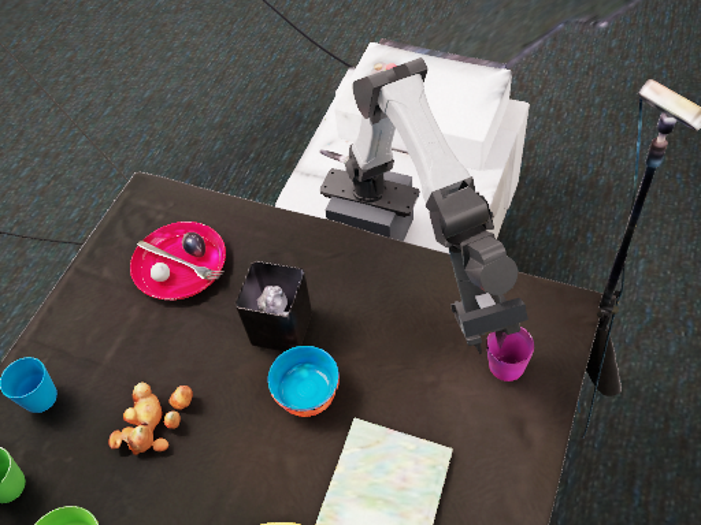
Operator: how far is the black bin at [266, 323] from pixel [126, 155] in real life
Use m. Roughly is fine. Format: JSON
Robot: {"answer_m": 1.4}
Operator: Estimate the camera's range to the black bin at [266, 323]. Use m. Roughly is fine. Format: JSON
Robot: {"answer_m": 1.3}
Operator: what is distance of the blue cup at [26, 384] to the camera
Use m. Roughly is fine. Format: JSON
Robot: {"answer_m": 1.3}
Operator: How far is the silver fork at [201, 271] from where the picture was taken? Use m. Roughly is fine. Format: JSON
Robot: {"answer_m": 1.5}
Operator: What distance separates the blue bowl at [300, 387] from the camera? Use m. Roughly is fine. Format: JSON
Robot: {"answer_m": 1.3}
Operator: Pixel [572, 8] and pixel [540, 239]: which is further from the camera? Format: JSON
Robot: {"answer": "pixel [572, 8]"}
Operator: what's the real distance the blue cup at [26, 384] to pixel [579, 484]
Use m. Roughly is fine. Format: JSON
Robot: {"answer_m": 1.2}
